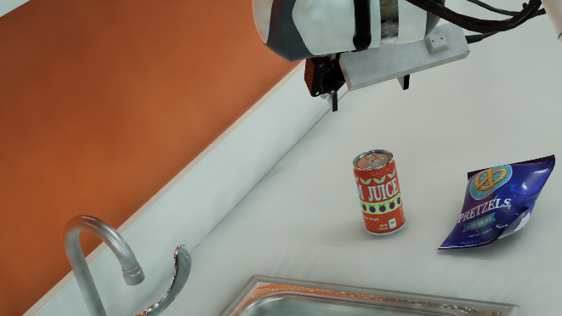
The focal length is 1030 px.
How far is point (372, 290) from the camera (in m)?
1.275
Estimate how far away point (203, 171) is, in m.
1.465
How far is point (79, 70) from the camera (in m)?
1.249
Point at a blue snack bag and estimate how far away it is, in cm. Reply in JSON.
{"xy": [494, 193], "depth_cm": 129.6}
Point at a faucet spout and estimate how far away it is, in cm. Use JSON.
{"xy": [127, 258], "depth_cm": 105.6}
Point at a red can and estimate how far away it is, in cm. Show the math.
Location: (389, 210)
Opposite edges: (370, 150), (387, 234)
Span in the image = sqrt((387 - 370)**2 + (234 - 150)**2) = 86 px
Physical span ~ 11.4 cm
Distance = focal length * physical span / span in the image = 1030 * 11.4 / 86 = 136.5 cm
